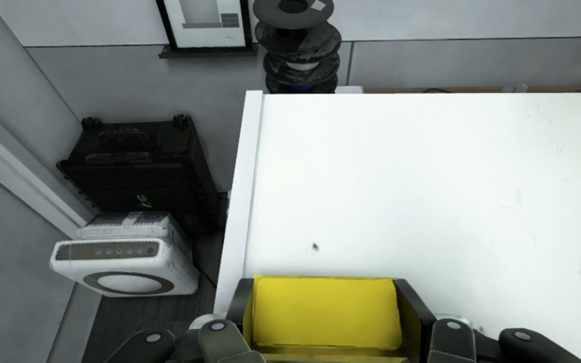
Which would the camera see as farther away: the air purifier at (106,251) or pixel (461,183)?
air purifier at (106,251)

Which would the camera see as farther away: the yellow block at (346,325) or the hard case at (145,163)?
hard case

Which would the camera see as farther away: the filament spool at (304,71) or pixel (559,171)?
filament spool at (304,71)

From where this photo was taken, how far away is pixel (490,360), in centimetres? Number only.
10.2

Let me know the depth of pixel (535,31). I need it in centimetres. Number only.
108.1

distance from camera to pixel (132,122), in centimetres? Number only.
140.4

